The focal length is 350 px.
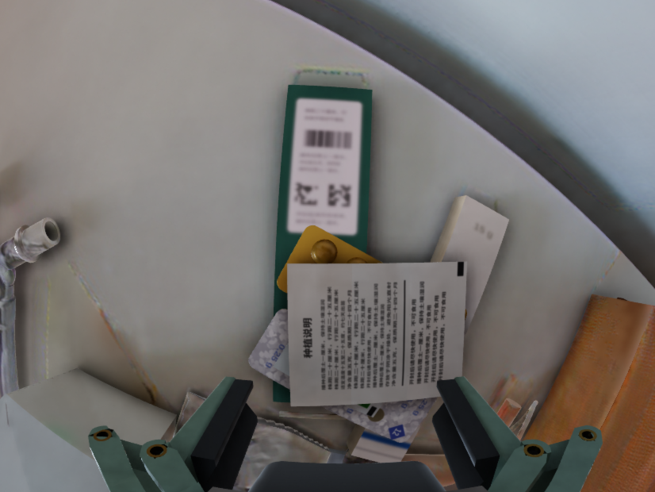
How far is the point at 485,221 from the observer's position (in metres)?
0.192

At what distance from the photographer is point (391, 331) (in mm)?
179

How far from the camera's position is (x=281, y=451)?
0.633 ft

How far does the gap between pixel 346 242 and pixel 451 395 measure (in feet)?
0.319

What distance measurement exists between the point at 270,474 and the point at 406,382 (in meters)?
0.158

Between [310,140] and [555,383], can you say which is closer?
[310,140]

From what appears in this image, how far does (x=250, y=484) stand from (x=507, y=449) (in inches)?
6.92

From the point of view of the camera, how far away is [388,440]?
0.186m

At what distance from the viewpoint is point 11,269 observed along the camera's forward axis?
7.02 inches

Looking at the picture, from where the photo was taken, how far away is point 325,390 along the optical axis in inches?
6.97

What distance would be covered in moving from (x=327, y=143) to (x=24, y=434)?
8.95 inches

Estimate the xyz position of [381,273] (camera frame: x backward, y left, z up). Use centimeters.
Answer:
(-17.9, -2.8, -1.4)

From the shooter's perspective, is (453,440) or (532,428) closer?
(453,440)

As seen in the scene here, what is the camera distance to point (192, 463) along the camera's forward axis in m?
0.084

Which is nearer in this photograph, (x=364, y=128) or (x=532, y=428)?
(x=364, y=128)

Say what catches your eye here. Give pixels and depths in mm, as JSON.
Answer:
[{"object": "white paper packet", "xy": [417, 347], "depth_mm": 180}, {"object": "long green box", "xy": [334, 199], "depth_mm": 185}]

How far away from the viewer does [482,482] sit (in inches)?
3.20

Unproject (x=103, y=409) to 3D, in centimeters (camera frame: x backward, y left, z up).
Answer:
(-16.9, 13.9, -10.3)
